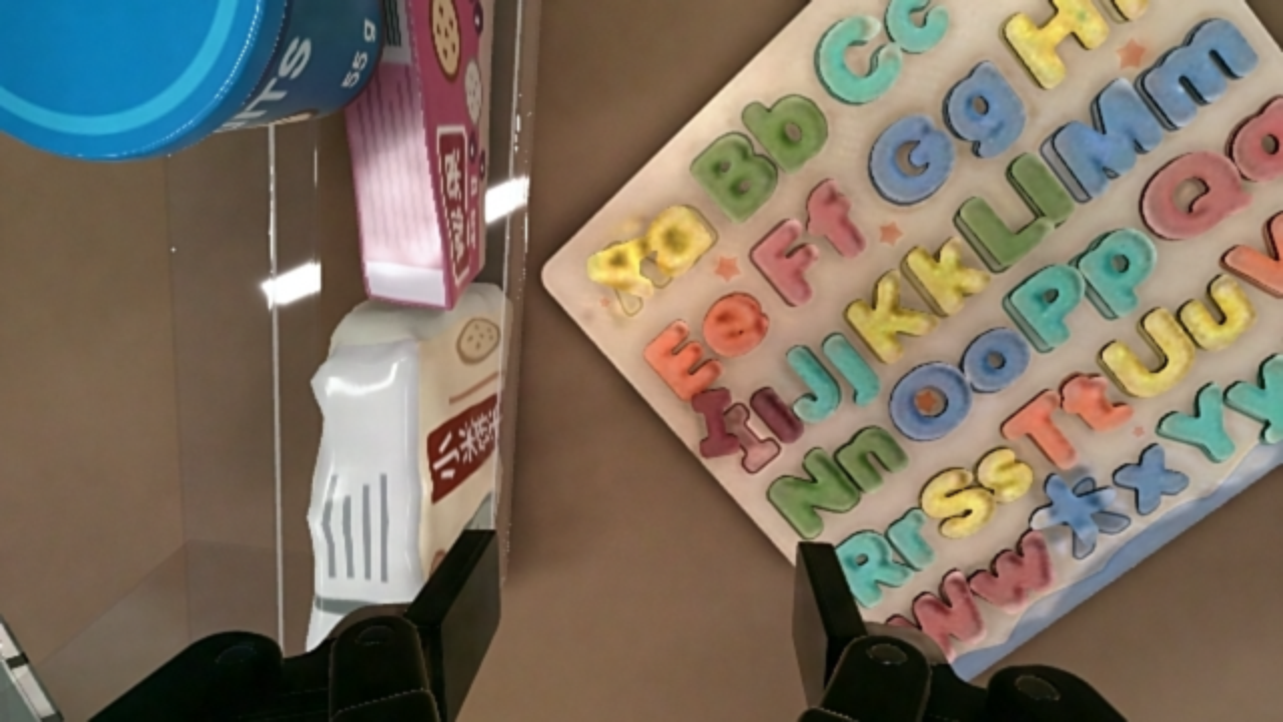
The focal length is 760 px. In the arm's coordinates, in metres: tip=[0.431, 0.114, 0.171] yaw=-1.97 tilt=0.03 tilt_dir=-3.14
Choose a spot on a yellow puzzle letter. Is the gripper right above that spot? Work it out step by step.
Yellow puzzle letter: pixel (624, 265)
Going straight down, the gripper lands at: (670, 358)
Offset right in the picture ≈ -0.022 m
Offset up in the picture ≈ 0.043 m
Picture right, in the arm's axes = (cos(yaw), sin(yaw)) = (cos(-1.97), sin(-1.97)) = (-0.389, -0.921)
Picture up, in the arm's axes = (-sin(yaw), cos(yaw)) = (0.921, -0.389)
Move = offset right × picture right + offset up × picture up = -0.022 × (-0.389, -0.921) + 0.043 × (0.921, -0.389) = (0.048, 0.004) m
Goal = tip + move = (0.431, 0.114) + (0.048, 0.004) = (0.479, 0.118) m
Distance to move = √(0.048² + 0.004²) = 0.048 m
Lined up (within 0.02 m)? 0.048 ≥ 0.02, so no
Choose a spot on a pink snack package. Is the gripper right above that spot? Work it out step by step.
Pink snack package: pixel (428, 55)
Going straight down, the gripper lands at: (670, 358)
Offset right in the picture ≈ -0.083 m
Offset up in the picture ≈ 0.121 m
Picture right, in the arm's axes = (cos(yaw), sin(yaw)) = (cos(-1.97), sin(-1.97)) = (-0.389, -0.921)
Picture up, in the arm's axes = (-sin(yaw), cos(yaw)) = (0.921, -0.389)
Move = offset right × picture right + offset up × picture up = -0.083 × (-0.389, -0.921) + 0.121 × (0.921, -0.389) = (0.144, 0.029) m
Goal = tip + move = (0.431, 0.114) + (0.144, 0.029) = (0.575, 0.143) m
Distance to move = √(0.144² + 0.029²) = 0.147 m
Lined up (within 0.02 m)? 0.147 ≥ 0.02, so no
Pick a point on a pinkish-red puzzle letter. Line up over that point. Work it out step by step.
Pinkish-red puzzle letter: pixel (1013, 576)
Going straight down, the gripper lands at: (670, 358)
Offset right in the picture ≈ 0.166 m
Offset up in the picture ≈ -0.105 m
Picture right, in the arm's axes = (cos(yaw), sin(yaw)) = (cos(-1.97), sin(-1.97)) = (-0.389, -0.921)
Picture up, in the arm's axes = (-sin(yaw), cos(yaw)) = (0.921, -0.389)
Move = offset right × picture right + offset up × picture up = 0.166 × (-0.389, -0.921) + (-0.105) × (0.921, -0.389) = (-0.161, -0.112) m
Goal = tip + move = (0.431, 0.114) + (-0.161, -0.112) = (0.270, 0.002) m
Distance to move = √((-0.161)² + (-0.112)²) = 0.196 m
Lined up before the move (within 0.02 m)? 0.196 ≥ 0.02, so no
